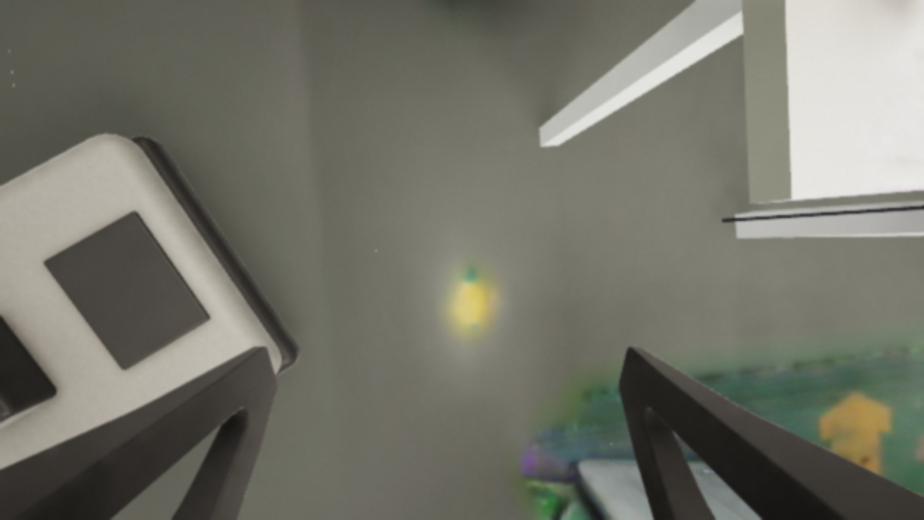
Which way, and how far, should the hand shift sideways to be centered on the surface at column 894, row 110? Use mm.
216 millimetres to the right
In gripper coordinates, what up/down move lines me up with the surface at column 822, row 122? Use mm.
34 millimetres up
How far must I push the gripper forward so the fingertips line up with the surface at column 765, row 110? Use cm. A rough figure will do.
14 centimetres
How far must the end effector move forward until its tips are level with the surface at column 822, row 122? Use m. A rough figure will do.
0.13 metres
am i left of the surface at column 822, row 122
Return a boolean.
true
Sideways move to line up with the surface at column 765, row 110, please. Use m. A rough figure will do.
0.16 metres to the right
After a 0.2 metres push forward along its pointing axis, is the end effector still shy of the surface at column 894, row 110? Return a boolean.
false
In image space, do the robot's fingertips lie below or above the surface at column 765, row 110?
below
